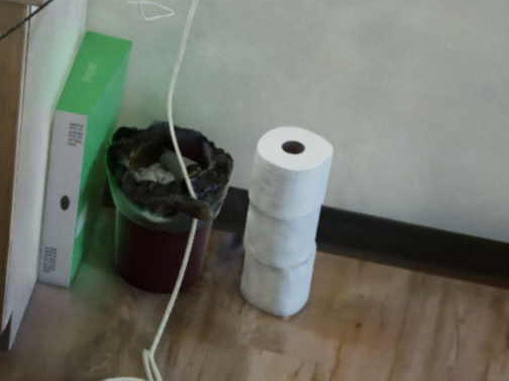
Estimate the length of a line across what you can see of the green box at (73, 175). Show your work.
Physical size ≈ 47.1 cm
Edge pixels: (53, 284), (101, 34)
Size in the image = sqrt((101 - 53)^2 + (284 - 34)^2) = 255 px
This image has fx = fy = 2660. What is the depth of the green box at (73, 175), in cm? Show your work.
Depth = focal length * physical size / size in the image = 2660 * 47.1 / 255 = 491.3 cm
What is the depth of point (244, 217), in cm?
504.2
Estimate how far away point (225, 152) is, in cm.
497.3
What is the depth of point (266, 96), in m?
4.882
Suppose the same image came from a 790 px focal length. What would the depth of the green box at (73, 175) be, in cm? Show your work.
Depth = focal length * physical size / size in the image = 790 * 47.1 / 255 = 145.9 cm
